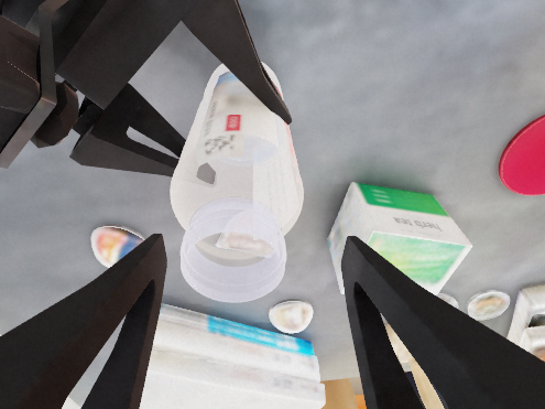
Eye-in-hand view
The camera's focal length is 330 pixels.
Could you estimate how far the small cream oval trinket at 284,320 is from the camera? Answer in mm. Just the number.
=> 439
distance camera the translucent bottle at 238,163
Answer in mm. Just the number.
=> 122
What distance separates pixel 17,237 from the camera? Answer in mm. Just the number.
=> 344
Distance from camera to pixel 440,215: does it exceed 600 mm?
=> nope
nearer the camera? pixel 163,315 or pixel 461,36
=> pixel 461,36
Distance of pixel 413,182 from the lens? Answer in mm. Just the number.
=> 328
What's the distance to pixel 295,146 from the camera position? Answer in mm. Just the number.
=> 299
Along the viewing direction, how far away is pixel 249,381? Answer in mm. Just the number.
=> 399
